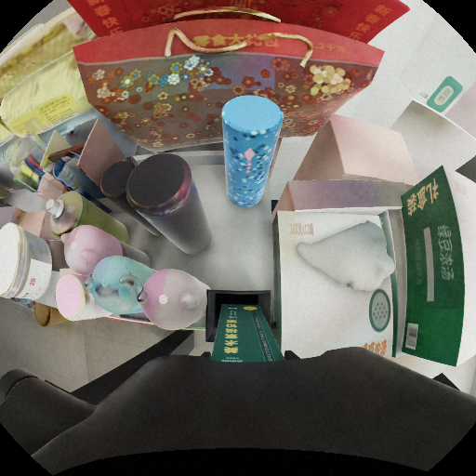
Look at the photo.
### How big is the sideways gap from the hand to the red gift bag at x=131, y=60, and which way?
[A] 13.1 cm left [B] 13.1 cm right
[A] 13.1 cm left

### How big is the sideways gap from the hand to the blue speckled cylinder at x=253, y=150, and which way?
1.1 cm right

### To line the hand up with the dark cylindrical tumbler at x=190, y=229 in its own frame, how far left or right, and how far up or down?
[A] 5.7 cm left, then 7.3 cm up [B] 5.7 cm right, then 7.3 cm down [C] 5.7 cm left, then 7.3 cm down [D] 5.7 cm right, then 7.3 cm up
[A] 5.7 cm left, then 7.3 cm up

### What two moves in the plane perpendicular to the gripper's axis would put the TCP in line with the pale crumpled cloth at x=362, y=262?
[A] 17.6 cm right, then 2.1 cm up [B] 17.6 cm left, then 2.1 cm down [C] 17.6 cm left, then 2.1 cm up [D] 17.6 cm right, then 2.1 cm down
[A] 17.6 cm right, then 2.1 cm up

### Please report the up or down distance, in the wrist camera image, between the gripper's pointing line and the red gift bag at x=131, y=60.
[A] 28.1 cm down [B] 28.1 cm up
[B] 28.1 cm up

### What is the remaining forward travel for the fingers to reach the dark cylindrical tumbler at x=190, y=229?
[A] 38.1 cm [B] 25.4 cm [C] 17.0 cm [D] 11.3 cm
[D] 11.3 cm

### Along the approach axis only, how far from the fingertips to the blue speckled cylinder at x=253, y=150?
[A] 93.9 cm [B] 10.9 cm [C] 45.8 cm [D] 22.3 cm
[B] 10.9 cm

